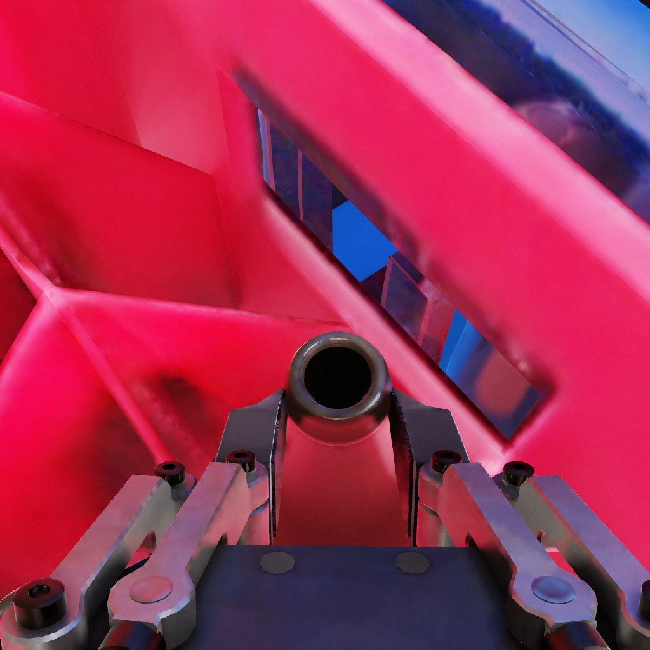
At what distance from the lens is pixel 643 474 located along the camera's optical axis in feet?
0.633

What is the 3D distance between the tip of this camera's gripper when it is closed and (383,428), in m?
0.016

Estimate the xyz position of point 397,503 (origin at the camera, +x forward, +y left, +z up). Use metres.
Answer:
(0.251, -0.024, -0.059)

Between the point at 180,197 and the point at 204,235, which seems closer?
the point at 180,197

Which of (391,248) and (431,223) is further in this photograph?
(391,248)

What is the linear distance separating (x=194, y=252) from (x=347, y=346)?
206 millimetres

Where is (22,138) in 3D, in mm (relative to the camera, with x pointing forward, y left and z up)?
(257, 103, 64)

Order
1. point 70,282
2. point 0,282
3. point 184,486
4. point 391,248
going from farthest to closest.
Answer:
point 391,248 > point 70,282 > point 0,282 > point 184,486

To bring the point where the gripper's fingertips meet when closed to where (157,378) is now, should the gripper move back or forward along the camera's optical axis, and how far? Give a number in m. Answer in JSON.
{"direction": "forward", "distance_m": 0.022}

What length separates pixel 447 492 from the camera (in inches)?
5.16

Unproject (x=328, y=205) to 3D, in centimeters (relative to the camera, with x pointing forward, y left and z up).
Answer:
(40.6, -0.2, 6.4)

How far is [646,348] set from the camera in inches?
6.40

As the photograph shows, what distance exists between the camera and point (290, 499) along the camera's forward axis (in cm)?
24.5

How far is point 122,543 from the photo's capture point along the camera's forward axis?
0.109 meters

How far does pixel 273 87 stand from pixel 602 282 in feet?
0.415

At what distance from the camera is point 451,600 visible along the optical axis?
10.5 cm

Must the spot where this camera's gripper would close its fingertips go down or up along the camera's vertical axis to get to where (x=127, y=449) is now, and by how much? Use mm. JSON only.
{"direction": "down", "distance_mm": 23}

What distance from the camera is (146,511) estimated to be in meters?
0.118

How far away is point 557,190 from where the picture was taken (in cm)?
16.5

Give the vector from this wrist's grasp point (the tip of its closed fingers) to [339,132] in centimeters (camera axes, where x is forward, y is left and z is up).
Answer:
(1.2, -0.1, 7.5)

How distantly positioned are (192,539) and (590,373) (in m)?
0.116

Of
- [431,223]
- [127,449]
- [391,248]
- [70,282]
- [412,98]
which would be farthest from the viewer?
[391,248]

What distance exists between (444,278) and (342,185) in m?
0.047

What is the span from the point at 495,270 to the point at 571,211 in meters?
0.035

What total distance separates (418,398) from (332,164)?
10.5 centimetres

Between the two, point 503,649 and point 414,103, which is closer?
point 503,649

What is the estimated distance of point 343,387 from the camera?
0.688 feet
